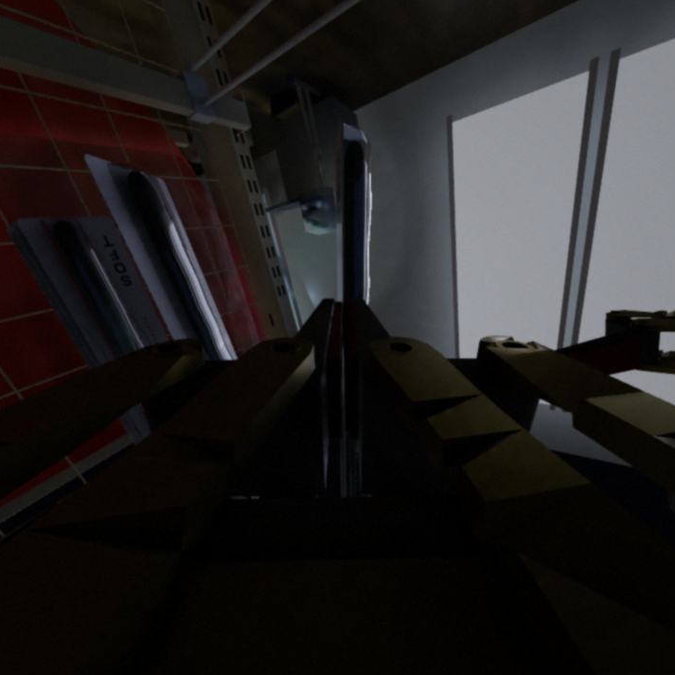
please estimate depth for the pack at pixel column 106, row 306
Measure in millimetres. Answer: Around 214 mm
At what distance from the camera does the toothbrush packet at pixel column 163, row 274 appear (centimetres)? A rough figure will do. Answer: Around 14 cm
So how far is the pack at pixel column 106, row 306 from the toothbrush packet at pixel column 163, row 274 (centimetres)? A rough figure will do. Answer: Around 12 cm
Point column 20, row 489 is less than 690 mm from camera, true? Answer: Yes
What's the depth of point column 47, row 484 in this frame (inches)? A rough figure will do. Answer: Around 13 in
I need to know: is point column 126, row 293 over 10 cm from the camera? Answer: Yes
